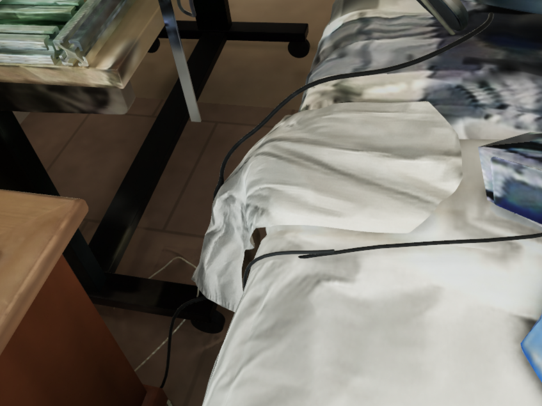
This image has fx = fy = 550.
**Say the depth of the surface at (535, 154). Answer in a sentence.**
It's about 54.6 cm away.

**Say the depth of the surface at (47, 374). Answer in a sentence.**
It's about 73.0 cm away.

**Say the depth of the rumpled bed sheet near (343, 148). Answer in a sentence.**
It's about 65.4 cm away.

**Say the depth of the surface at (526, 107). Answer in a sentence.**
It's about 67.0 cm away.

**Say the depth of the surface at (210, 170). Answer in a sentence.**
It's about 160.8 cm away.

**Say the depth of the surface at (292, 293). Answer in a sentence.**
It's about 54.8 cm away.

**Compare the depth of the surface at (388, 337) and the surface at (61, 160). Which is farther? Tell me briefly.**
The surface at (61, 160), I'd say.

